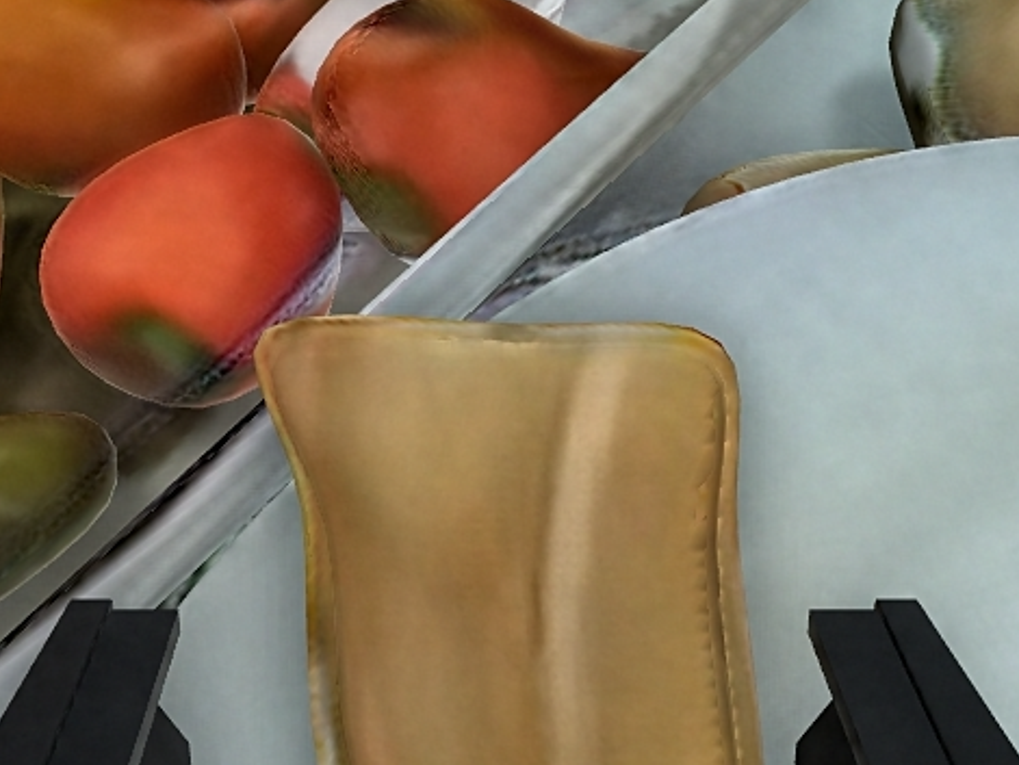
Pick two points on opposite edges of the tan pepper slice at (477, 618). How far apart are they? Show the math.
Real span ≈ 5.4 cm
Endpoints: (305, 630), (745, 601)
Span in pixels = √((745 - 305)² + (630 - 601)²) = 441 px
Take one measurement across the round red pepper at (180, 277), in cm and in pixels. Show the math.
Real span ≈ 6.4 cm
Endpoints: (61, 337), (340, 197)
Span in pixels = √((340 - 61)² + (337 - 197)²) = 312 px
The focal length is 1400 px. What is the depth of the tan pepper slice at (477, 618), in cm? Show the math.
Distance = focal length · real span / span in pixels = 1400 · 5.4 / 441 = 17.1 cm
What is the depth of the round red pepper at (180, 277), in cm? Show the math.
Distance = focal length · real span / span in pixels = 1400 · 6.4 / 312 = 28.7 cm
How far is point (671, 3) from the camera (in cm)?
35.6
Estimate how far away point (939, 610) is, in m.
0.189
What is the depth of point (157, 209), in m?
0.281
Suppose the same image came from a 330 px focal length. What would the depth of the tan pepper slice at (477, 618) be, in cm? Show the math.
Distance = focal length · real span / span in pixels = 330 · 5.4 / 441 = 4.0 cm
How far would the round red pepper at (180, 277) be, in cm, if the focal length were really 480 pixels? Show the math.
Distance = focal length · real span / span in pixels = 480 · 6.4 / 312 = 9.8 cm
